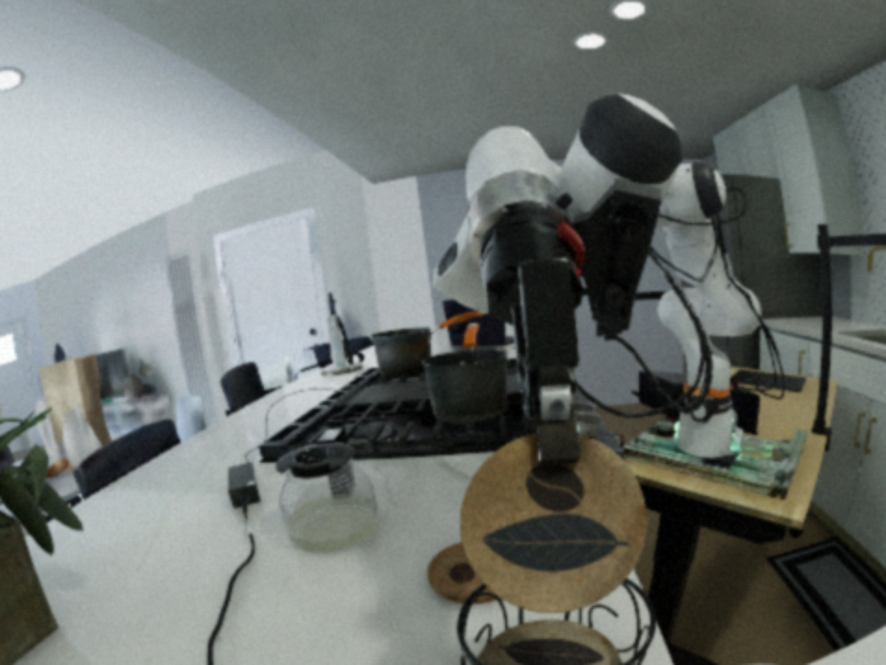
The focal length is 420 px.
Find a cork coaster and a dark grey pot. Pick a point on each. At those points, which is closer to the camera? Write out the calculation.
Cork coaster: pixel (524, 545), depth ≈ 19.8 cm
Dark grey pot: pixel (452, 394), depth ≈ 76.0 cm
Compare the depths: 19.8 < 76.0
Closer: cork coaster
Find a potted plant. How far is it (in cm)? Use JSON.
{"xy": [6, 578], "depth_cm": 23.1}
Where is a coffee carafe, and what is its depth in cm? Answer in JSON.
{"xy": [325, 482], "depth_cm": 44.8}
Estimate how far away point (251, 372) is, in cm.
190.7
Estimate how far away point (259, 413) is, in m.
1.17
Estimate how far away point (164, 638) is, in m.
0.30
